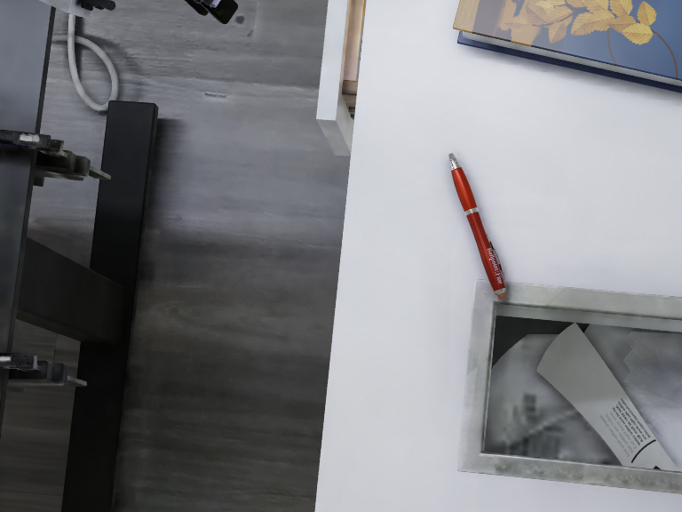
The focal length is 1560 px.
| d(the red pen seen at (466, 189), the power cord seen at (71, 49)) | 1.12 m |
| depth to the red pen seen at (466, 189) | 1.34 m |
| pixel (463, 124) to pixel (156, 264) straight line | 0.99 m |
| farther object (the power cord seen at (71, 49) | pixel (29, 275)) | the power cord seen at (71, 49) |
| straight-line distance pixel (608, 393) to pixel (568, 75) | 0.31 m |
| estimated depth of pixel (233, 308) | 2.25 m |
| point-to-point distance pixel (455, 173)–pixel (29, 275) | 0.61 m |
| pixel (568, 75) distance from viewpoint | 1.36 m |
